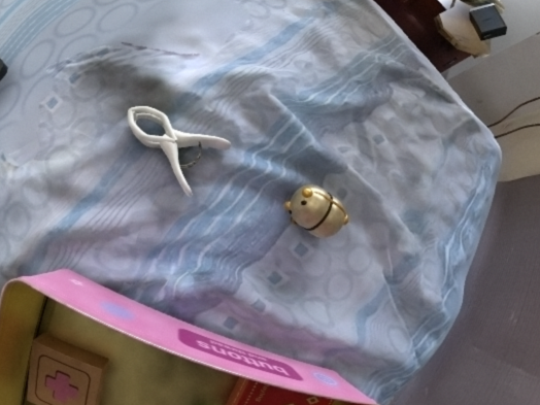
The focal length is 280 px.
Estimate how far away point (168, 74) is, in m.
0.206
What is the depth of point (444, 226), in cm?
26.1
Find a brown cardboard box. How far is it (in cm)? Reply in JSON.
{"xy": [58, 366], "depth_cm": 16.6}
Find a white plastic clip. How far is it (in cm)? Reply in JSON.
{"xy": [171, 140], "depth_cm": 19.1}
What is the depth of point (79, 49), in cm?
19.5
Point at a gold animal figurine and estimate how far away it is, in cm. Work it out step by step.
Pixel: (305, 205)
Edges: (292, 195), (340, 229)
Apparent size = √((340 - 292)² + (229 - 195)²) = 59 px
Physical size ≈ 4.4 cm
Depth = focal length · physical size / apparent size = 280 · 4.4 / 59 = 20.9 cm
